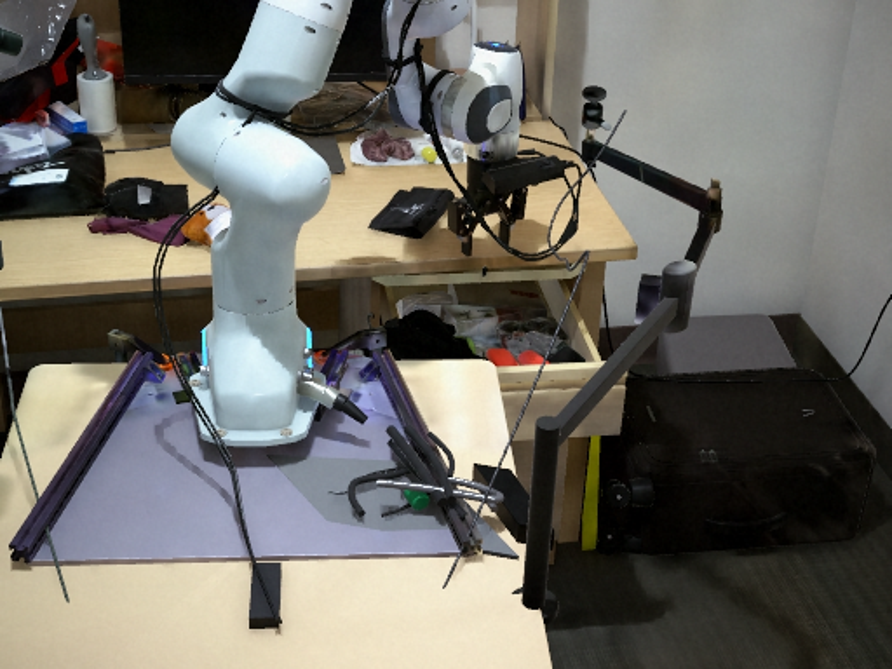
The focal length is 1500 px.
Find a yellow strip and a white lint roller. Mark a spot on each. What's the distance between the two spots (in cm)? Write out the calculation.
Yellow strip: at (586, 516), depth ≈ 302.2 cm
White lint roller: at (89, 100), depth ≈ 282.2 cm
Difference across the image ≈ 125.3 cm
Depth difference = 302.2 − 282.2 = 20.0 cm
Straight-line distance = √(difference across the image² + depth difference²) = √(125.3² + 20.0²) = 126.9 cm
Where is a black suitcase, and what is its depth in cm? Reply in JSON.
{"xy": [718, 497], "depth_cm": 299.3}
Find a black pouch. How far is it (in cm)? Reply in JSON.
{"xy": [410, 204], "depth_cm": 267.1}
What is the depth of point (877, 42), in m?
3.240
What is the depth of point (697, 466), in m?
2.966
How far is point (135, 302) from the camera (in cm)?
328.6
